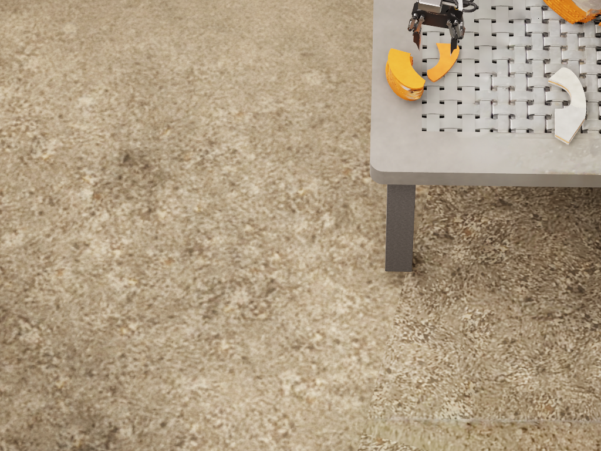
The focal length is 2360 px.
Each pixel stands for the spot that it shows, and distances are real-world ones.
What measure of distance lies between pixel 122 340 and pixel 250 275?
0.292 meters

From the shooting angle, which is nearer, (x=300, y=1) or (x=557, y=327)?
(x=557, y=327)

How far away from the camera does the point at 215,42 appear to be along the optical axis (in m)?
5.062

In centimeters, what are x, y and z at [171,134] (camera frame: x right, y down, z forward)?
(-26.8, -18.9, 492.1)

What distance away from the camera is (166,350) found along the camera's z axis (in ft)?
15.142

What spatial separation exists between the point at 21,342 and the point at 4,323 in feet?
0.182

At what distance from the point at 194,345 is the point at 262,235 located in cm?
29.3

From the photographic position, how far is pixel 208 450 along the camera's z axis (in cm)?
448.5

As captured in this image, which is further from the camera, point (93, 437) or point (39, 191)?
point (39, 191)

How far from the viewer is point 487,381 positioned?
14.975 feet

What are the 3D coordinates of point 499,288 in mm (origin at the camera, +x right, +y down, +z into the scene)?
(394, 125, 4688)

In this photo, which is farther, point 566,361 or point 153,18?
point 153,18

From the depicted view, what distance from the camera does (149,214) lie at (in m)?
4.804

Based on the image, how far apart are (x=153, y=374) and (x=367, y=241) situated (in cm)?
52.2

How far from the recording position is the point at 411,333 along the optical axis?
463.0 cm

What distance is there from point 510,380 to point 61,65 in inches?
47.64

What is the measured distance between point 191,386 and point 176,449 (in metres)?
0.141

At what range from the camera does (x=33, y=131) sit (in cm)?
493.0

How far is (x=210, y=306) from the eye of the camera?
4.673 m

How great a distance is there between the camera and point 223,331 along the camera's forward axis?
4639mm

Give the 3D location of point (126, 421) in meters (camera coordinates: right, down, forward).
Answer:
(-0.333, 0.375, 4.524)
